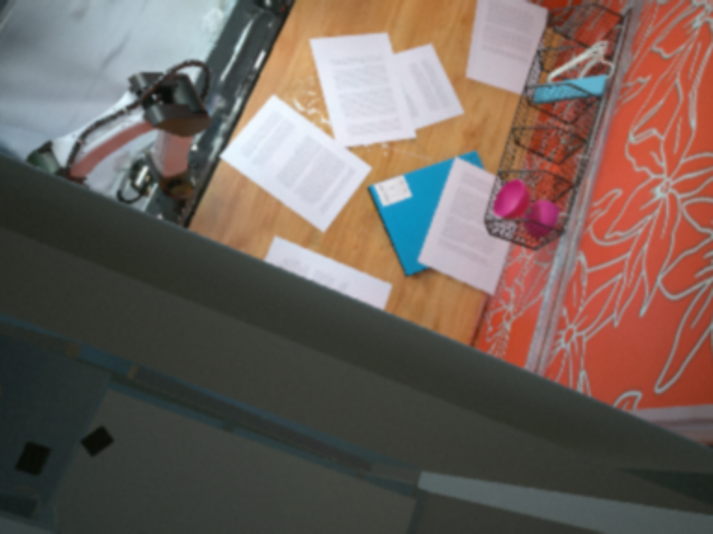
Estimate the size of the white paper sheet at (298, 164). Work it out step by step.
Physical size ≈ 29.2 cm
Edges: (247, 126), (347, 200)
Apparent size = √((347 - 247)² + (200 - 126)²) = 124 px
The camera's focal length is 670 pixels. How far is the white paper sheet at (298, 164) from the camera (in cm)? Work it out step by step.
Depth = focal length · physical size / apparent size = 670 · 29.2 / 124 = 157.8 cm
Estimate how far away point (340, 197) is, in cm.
161.5
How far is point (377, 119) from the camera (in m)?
1.689
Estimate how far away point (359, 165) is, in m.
1.648
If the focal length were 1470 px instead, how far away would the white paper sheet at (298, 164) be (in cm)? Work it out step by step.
Depth = focal length · physical size / apparent size = 1470 · 29.2 / 124 = 346.2 cm
